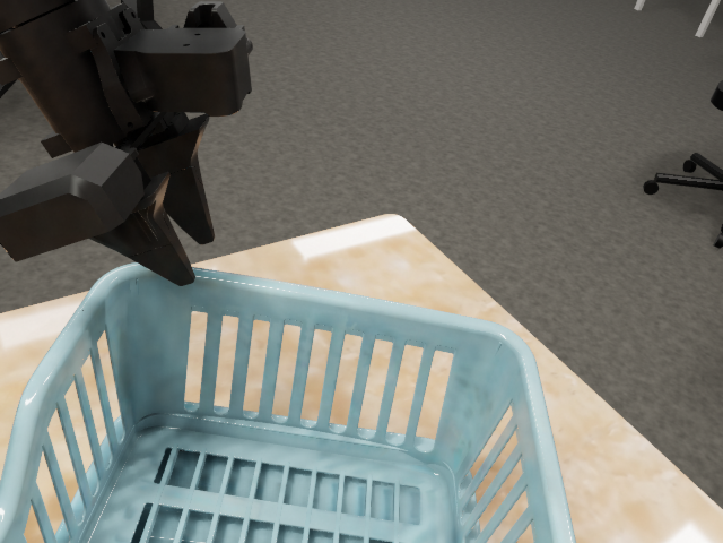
So how far away from us is pixel 533,414 in this picture? I need it in millimetres. Leave out the unit.
Answer: 355
Length of the straight line joining the blue dishrack @ 220,497 and pixel 573,433? I need it in millimetres. Leave out the unit.
Answer: 337
How far off is pixel 414,459 from pixel 180,363? I need it in millimetres. Leave out the unit.
Answer: 187
Distance from pixel 533,414 to pixel 398,279? I need it in millimetres. Leave out the unit.
Answer: 387
Identify the one closer to the camera: pixel 88,44 or the blue dishrack @ 220,497.
Answer: pixel 88,44
Check: pixel 390,364 nearer than 310 mm to camera? True or false?
Answer: false
Find which of pixel 398,279 and pixel 414,459 lies farther from the camera.
Answer: pixel 398,279
Can you tell how far pixel 180,363 is from the camera? I need it in millimetres. Leave out the unit.
Answer: 437
